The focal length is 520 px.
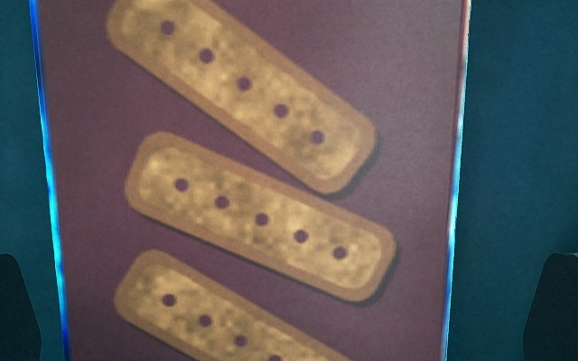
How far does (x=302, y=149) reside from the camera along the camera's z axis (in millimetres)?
64

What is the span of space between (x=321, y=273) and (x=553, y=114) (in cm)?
7.3

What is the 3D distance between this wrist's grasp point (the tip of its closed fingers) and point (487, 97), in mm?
64

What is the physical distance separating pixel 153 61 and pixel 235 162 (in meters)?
0.015

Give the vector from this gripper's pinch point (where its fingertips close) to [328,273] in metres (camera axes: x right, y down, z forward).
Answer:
(0.006, -0.005, -0.012)

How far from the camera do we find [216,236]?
66 mm

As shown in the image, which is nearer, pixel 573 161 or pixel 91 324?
pixel 91 324

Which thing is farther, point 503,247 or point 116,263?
point 503,247

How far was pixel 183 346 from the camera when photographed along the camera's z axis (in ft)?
0.228

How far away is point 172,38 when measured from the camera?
0.061 metres

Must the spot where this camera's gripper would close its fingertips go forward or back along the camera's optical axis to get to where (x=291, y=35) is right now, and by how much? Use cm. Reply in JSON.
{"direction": "back", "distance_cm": 1.8}

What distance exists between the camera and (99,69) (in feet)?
0.203

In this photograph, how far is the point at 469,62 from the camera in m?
0.109

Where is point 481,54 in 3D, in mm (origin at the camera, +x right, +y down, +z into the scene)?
(41, -26, 109)

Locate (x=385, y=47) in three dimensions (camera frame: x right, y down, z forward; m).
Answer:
(0.011, -0.016, 0.061)

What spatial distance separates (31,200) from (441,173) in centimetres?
9.2

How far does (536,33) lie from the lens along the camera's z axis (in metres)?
0.108

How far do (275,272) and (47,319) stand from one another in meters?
0.080

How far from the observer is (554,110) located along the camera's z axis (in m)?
0.111

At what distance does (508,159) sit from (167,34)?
3.24 inches

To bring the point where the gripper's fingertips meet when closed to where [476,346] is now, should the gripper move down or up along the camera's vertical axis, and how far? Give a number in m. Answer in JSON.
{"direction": "down", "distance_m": 0.023}

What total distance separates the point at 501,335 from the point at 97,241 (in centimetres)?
9.8

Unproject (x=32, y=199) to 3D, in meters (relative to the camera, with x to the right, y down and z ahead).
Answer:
(-0.057, 0.004, 0.115)

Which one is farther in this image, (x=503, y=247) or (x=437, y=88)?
(x=503, y=247)

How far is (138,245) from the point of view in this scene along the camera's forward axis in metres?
0.067
